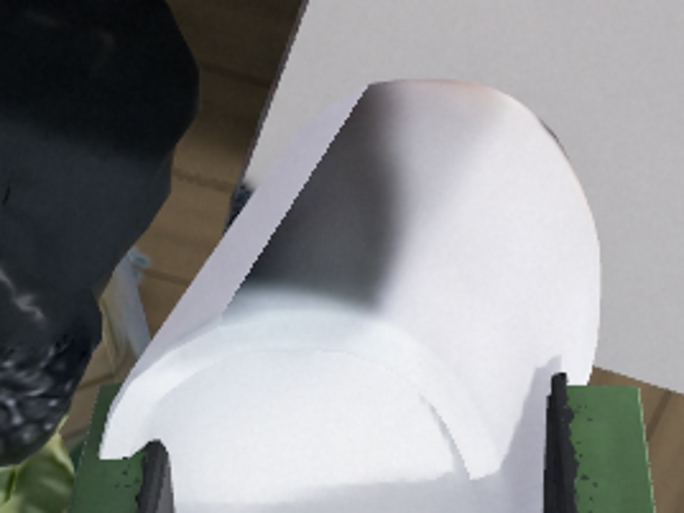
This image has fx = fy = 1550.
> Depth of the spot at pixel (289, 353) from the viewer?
14 cm
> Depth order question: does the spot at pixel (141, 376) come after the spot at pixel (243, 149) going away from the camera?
no
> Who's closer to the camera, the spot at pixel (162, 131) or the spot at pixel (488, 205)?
the spot at pixel (488, 205)
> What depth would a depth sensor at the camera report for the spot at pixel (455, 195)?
15 cm
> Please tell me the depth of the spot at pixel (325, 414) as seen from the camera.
14 cm
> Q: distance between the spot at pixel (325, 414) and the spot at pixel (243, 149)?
62 cm
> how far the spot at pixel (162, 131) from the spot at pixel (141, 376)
36 cm
